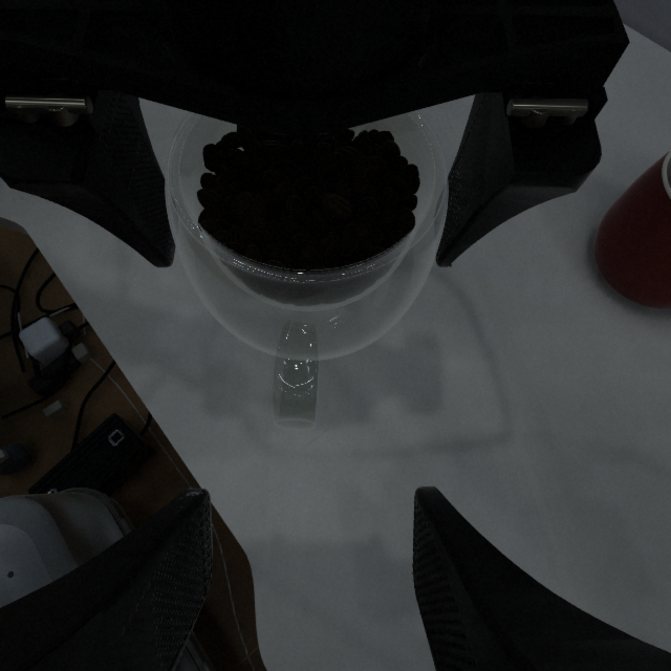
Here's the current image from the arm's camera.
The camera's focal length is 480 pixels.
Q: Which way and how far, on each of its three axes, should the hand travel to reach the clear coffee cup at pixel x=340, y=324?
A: 0.007 m right, 0.039 m up, 0.045 m forward
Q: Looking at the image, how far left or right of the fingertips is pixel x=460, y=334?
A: 0.096 m right
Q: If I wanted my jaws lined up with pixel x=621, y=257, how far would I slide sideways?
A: 0.201 m right
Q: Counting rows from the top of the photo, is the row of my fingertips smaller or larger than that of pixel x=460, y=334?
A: larger
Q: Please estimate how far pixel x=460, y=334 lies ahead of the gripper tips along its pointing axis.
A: 0.236 m
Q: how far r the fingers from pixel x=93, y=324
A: 0.297 m
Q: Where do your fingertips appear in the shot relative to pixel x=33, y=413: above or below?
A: below
